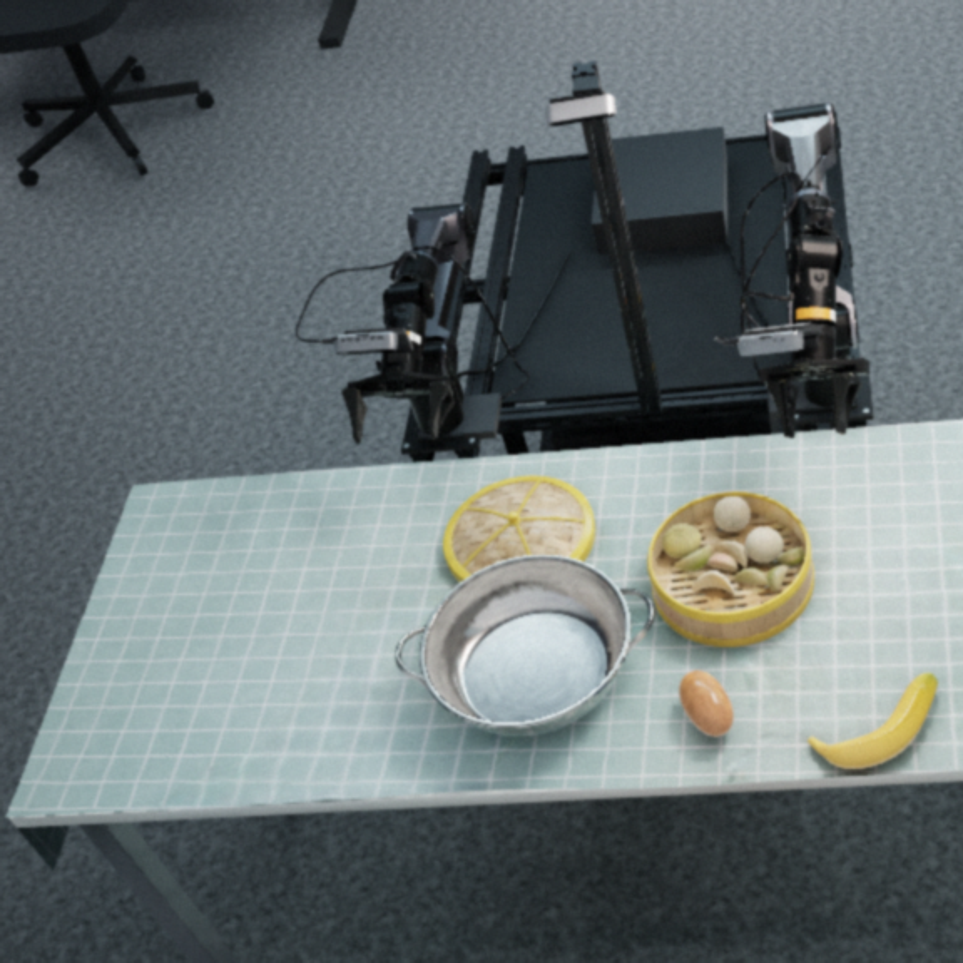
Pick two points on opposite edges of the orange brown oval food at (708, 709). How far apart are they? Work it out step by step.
Real size: about 9.0 cm
Endpoints: (690, 672), (722, 735)
Apparent size = sqrt((722 - 690)^2 + (735 - 672)^2) = 71 px
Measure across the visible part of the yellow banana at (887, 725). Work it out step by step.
Real size: about 14.8 cm
Endpoints: (829, 760), (932, 700)
Apparent size = sqrt((932 - 829)^2 + (760 - 700)^2) = 119 px
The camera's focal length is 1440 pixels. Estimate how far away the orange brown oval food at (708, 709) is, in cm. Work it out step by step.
Distance from the camera = focal length * real size / apparent size = 1440 * 9.0 / 71 = 182.5 cm
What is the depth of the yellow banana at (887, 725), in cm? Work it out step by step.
Distance from the camera = focal length * real size / apparent size = 1440 * 14.8 / 119 = 179.1 cm
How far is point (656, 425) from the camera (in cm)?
251.8
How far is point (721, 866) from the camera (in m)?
2.50
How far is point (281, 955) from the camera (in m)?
2.51
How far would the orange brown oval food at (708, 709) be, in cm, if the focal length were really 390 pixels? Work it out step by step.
Distance from the camera = focal length * real size / apparent size = 390 * 9.0 / 71 = 49.4 cm
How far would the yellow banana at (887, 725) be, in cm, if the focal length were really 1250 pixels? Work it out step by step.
Distance from the camera = focal length * real size / apparent size = 1250 * 14.8 / 119 = 155.5 cm
